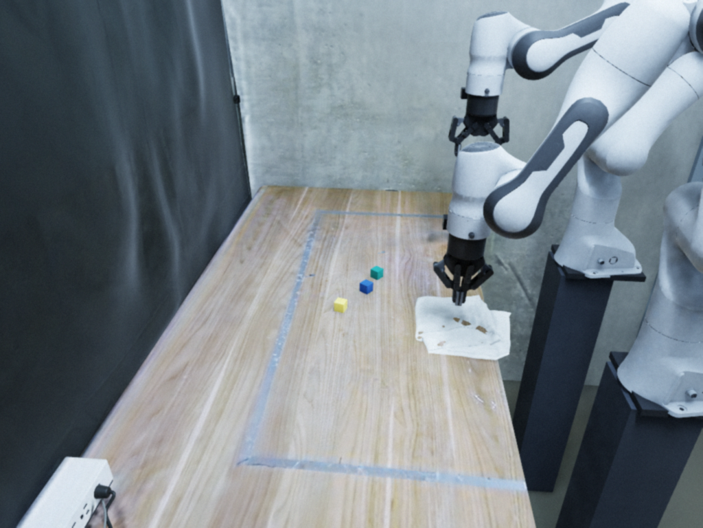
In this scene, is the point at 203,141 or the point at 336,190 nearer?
the point at 203,141

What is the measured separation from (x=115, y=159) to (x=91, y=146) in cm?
7.8

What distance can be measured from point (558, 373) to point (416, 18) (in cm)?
118.4

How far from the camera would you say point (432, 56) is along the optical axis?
1741 millimetres

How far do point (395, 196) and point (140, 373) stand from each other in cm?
112.7

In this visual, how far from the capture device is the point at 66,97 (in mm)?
760

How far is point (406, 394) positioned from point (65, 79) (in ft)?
2.543

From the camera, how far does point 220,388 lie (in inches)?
40.98

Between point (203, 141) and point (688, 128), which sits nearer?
point (203, 141)

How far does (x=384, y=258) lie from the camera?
1.513 metres

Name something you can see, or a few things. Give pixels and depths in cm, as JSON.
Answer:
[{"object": "white power strip box", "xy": [84, 491], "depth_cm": 77.9}, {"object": "white cloth", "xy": [443, 309], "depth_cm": 128.2}]

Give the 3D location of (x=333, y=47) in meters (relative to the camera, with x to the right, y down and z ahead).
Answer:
(-0.058, -0.710, 1.756)

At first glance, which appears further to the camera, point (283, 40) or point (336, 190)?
point (336, 190)

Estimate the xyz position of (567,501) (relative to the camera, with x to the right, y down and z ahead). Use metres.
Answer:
(0.533, 0.586, 1.318)

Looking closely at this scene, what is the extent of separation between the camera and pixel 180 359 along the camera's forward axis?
1.118 metres

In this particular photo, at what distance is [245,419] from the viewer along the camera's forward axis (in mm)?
971

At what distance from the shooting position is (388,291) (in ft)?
4.460

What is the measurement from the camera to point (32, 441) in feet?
2.476
